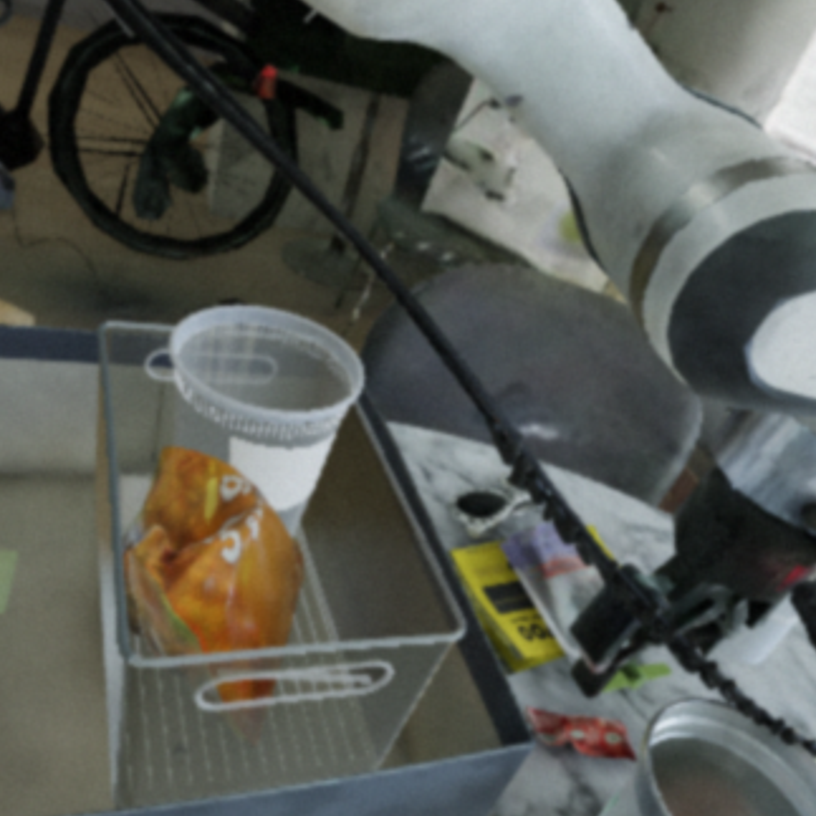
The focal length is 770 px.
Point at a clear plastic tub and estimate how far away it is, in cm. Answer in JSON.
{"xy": [253, 357], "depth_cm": 51.0}
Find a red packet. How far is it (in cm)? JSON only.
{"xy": [615, 738], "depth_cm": 46.6}
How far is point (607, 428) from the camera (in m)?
0.960
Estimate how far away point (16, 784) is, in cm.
36.7
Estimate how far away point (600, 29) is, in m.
0.333
